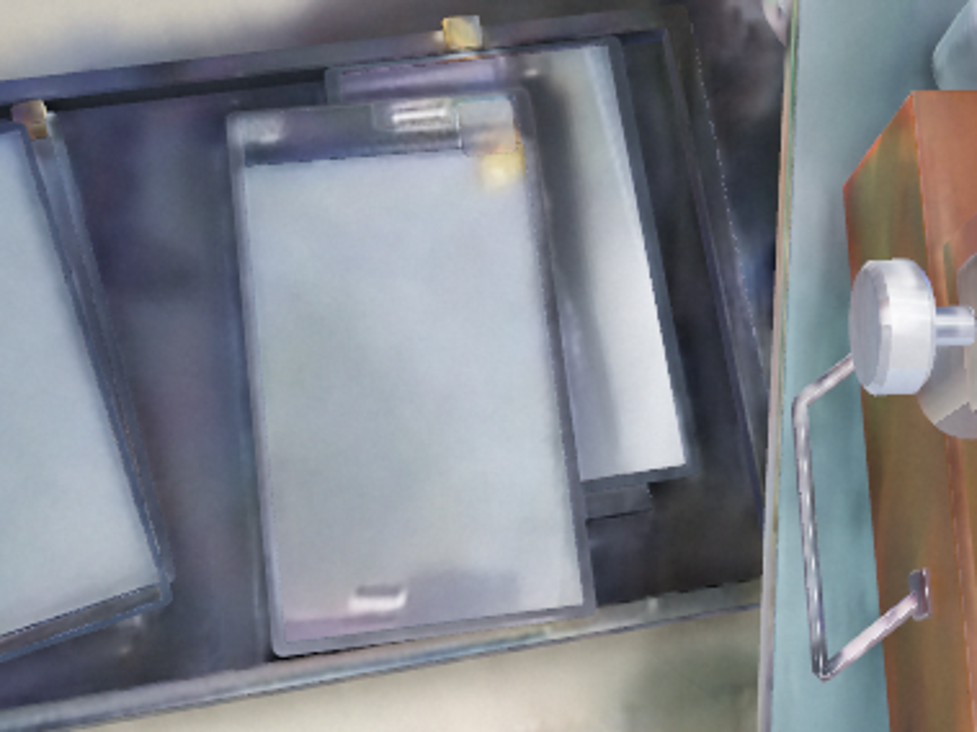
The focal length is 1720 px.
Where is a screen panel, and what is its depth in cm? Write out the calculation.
Pixel: (462, 413)
Opposite edges: (387, 100), (434, 636)
Size in pixels = sqrt((434 - 387)^2 + (636 - 100)^2) = 538 px
Real size: about 27.2 cm
Distance = focal length * real size / size in pixels = 1720 * 27.2 / 538 = 87.0 cm
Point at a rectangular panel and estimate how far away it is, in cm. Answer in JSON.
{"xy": [60, 186], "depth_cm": 84.9}
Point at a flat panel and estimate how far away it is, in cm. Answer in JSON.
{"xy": [583, 189], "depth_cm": 88.6}
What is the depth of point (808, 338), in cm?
72.5
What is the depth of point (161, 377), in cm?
84.9
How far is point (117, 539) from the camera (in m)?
0.808
